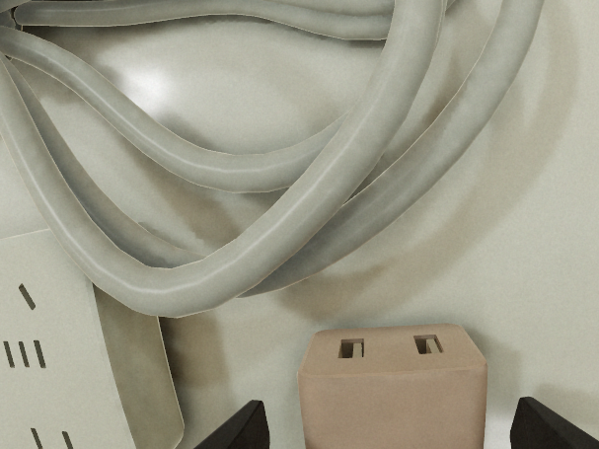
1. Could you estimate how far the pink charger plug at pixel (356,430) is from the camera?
80 millimeters
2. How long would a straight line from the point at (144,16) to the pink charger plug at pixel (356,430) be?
118 millimeters
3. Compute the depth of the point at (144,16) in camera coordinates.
109 millimeters
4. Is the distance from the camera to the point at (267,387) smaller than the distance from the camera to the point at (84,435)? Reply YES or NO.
NO
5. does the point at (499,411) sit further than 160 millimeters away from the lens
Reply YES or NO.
NO
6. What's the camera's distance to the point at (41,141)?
79 millimeters
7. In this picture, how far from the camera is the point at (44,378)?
94 millimeters
